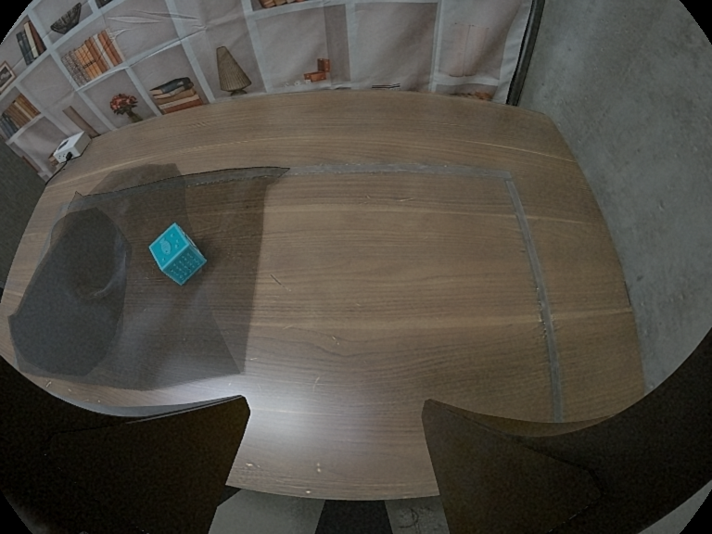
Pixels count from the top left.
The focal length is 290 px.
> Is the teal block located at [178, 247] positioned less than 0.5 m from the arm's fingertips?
Yes.
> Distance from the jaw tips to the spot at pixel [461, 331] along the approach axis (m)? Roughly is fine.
0.21 m.
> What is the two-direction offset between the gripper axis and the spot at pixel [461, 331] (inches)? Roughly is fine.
Right: 6 in / down: 5 in.
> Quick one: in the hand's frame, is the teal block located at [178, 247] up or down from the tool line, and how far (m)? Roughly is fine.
Down: 0.02 m.
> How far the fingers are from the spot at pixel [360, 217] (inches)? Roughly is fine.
13 in.
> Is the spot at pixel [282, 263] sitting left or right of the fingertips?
Left.
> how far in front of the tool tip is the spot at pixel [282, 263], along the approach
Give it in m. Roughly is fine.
0.28 m.
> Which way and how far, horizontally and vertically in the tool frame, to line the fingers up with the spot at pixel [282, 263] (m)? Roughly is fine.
Left: 0.09 m / down: 0.06 m.
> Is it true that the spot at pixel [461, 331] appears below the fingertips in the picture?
No.
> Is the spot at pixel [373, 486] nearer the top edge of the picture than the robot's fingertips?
No.
